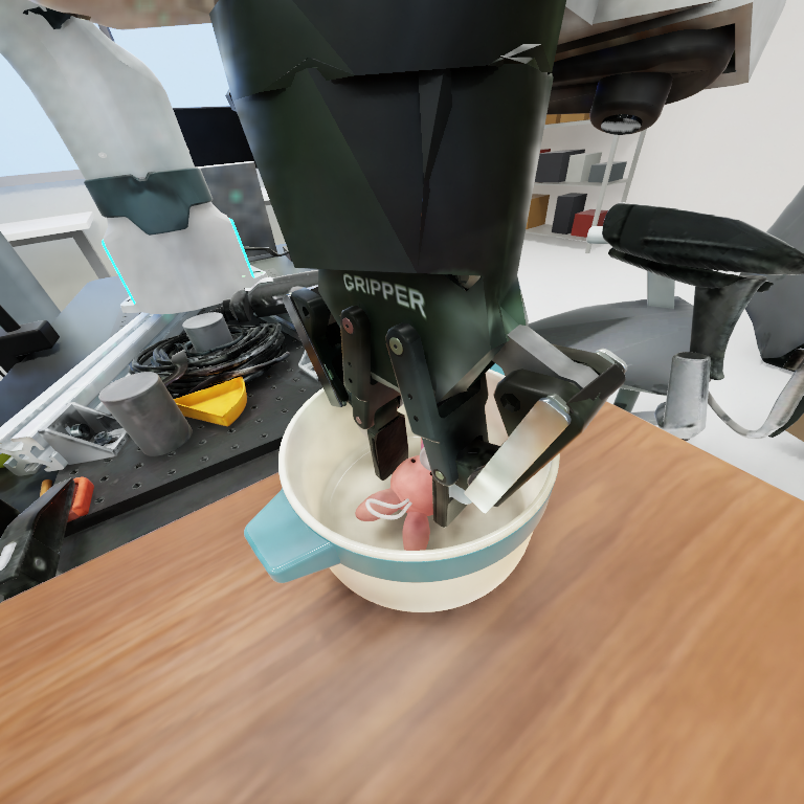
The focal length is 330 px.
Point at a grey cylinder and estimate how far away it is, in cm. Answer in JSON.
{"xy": [138, 409], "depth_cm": 26.4}
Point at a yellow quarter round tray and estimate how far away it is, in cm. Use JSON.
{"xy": [213, 408], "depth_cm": 33.1}
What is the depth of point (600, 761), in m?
0.109
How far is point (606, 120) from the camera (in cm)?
10.7
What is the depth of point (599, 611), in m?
0.142
